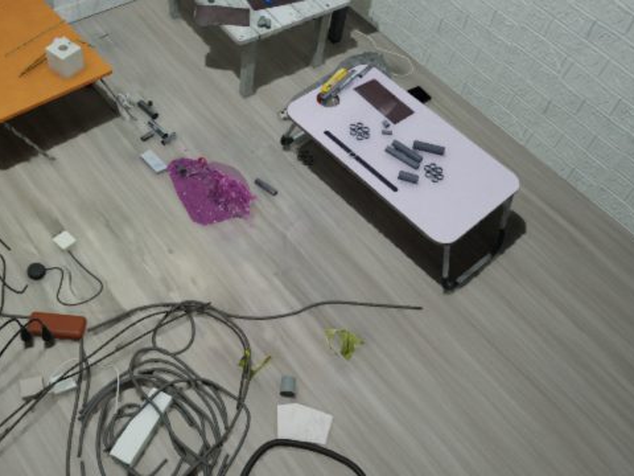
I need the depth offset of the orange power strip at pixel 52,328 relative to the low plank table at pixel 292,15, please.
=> Approx. -1.8 feet.
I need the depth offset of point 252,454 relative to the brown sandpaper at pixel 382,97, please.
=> Approx. -1.7 feet.
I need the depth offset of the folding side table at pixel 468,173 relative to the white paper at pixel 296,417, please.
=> Approx. 0.9 feet.
